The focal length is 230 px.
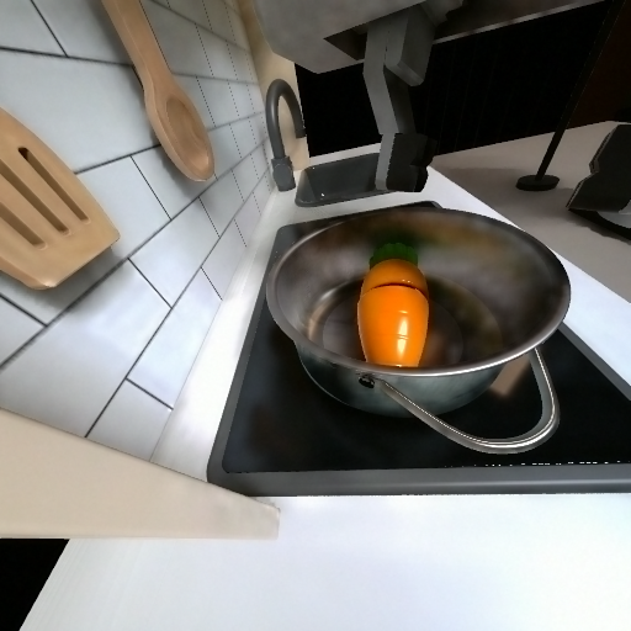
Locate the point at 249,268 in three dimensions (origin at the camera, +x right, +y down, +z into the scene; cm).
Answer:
(-6.9, -5.0, 23.7)

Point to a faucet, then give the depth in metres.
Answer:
(279, 86), 0.348 metres

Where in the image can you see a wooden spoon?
(196, 152)

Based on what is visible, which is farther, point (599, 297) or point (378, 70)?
point (599, 297)

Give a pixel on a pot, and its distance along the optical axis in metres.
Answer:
(465,275), 0.138 metres

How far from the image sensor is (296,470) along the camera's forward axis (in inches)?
3.83

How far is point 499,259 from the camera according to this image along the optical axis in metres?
0.113

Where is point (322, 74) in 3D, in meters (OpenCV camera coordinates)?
(0.042, -1.502, 1.407)

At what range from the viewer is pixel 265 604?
2.97 inches

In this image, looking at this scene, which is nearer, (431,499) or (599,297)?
(431,499)

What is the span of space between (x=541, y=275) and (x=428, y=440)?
8.0cm

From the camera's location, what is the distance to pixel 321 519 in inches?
3.46

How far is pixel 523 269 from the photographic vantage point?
0.099 meters

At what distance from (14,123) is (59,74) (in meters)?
0.059

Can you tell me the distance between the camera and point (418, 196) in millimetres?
288

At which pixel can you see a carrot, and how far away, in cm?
(383, 332), 10.2 cm

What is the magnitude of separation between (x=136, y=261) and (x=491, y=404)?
0.626 feet

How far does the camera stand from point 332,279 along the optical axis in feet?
0.554

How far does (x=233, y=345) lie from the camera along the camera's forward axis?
16.2cm

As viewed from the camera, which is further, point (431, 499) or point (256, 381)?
point (256, 381)

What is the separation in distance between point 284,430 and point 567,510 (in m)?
0.108
